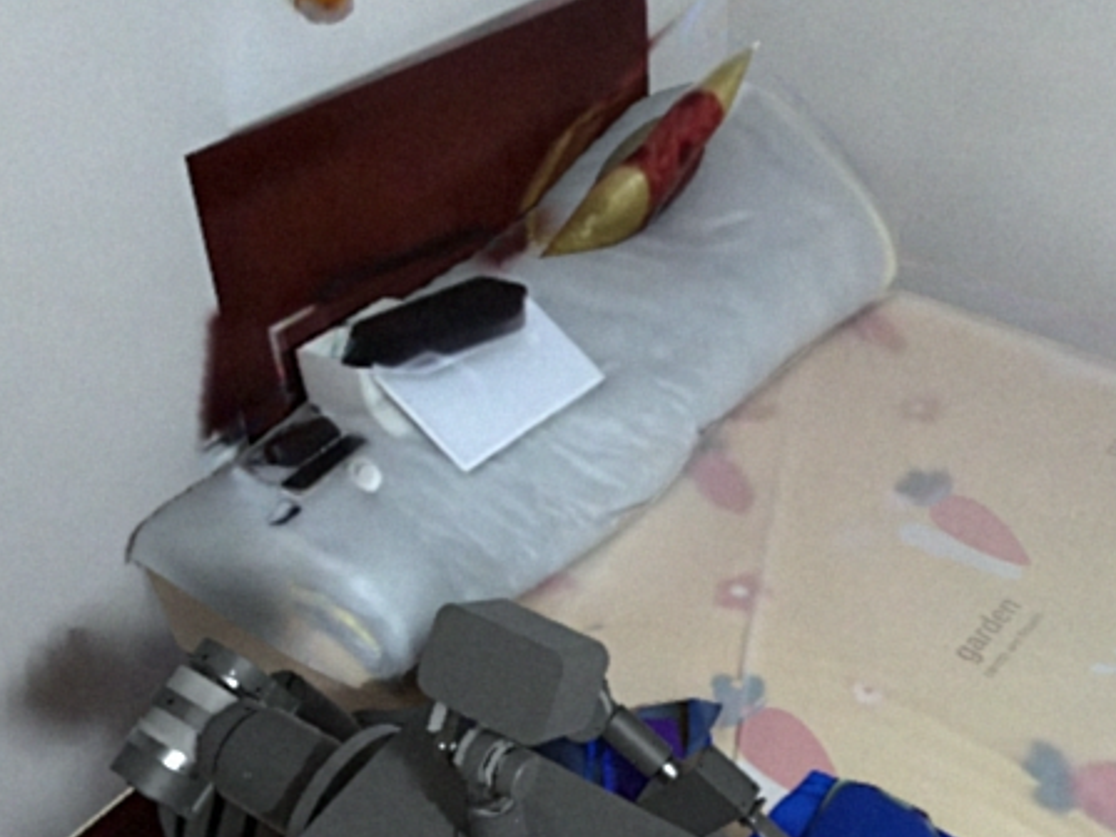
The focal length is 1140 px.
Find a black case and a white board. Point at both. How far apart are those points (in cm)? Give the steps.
Black case: at (444, 327), depth ≈ 200.1 cm
White board: at (487, 397), depth ≈ 196.0 cm
Gap across the image ≈ 14.8 cm
Depth gap = 200.1 - 196.0 = 4.1 cm
Straight-line distance = √(gap across the image² + depth gap²) = √(14.8² + 4.1²) = 15.4 cm
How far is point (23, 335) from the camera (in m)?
1.746
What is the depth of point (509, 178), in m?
2.440
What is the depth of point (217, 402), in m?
2.098
